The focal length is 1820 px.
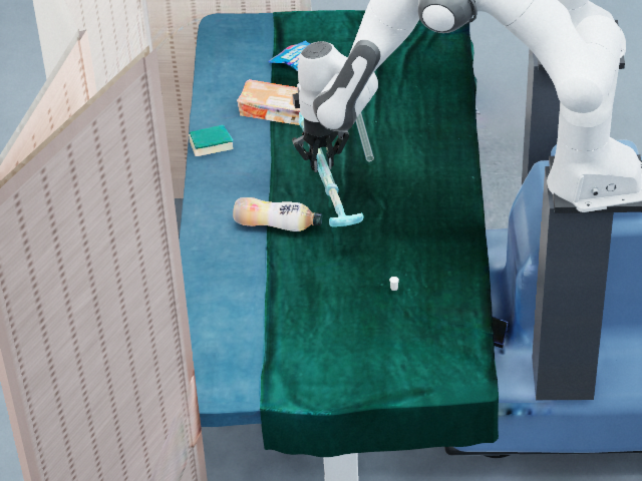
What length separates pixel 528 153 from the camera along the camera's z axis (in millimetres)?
4538

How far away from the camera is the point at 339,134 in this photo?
419.7cm

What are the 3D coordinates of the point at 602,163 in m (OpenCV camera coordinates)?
(0.603, -0.164, 3.898)

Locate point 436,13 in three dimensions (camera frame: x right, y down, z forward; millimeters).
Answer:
(234, -458, 3671)

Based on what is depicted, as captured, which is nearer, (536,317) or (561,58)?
(561,58)

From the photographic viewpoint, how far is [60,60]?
123.22 inches

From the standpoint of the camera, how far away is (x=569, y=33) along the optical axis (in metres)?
3.694

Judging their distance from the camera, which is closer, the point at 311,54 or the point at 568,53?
the point at 568,53

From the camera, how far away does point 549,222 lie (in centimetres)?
399.5

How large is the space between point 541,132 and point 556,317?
518 mm

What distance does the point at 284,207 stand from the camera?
4186 millimetres

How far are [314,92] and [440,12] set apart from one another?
1.572 feet

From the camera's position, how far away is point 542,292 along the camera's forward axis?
418.1 centimetres

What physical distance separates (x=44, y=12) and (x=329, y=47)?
713 millimetres

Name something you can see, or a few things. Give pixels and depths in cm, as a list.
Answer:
- glass tube (366, 145): 440.4 cm
- drink bottle (256, 213): 419.5 cm
- toy water pump (325, 171): 421.2 cm

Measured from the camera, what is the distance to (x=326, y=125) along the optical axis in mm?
3974

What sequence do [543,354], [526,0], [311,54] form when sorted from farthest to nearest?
[543,354]
[311,54]
[526,0]

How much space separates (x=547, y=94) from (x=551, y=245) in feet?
1.644
